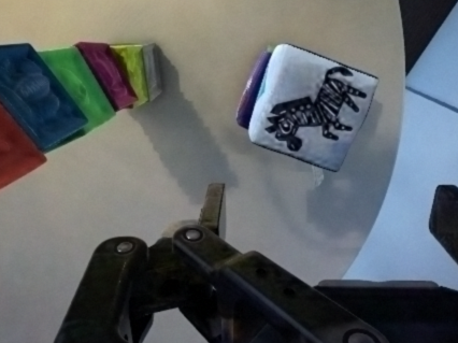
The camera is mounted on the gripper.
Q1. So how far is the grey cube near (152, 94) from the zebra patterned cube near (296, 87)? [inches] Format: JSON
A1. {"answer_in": 7.4}

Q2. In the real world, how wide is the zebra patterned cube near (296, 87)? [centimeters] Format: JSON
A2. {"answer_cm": 8.2}

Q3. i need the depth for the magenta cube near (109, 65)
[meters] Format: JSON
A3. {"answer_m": 0.305}

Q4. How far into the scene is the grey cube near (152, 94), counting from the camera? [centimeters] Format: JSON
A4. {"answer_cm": 40.3}

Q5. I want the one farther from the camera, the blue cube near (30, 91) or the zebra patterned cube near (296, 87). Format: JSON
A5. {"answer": "zebra patterned cube"}

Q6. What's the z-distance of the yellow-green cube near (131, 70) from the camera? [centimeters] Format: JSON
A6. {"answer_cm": 34.5}

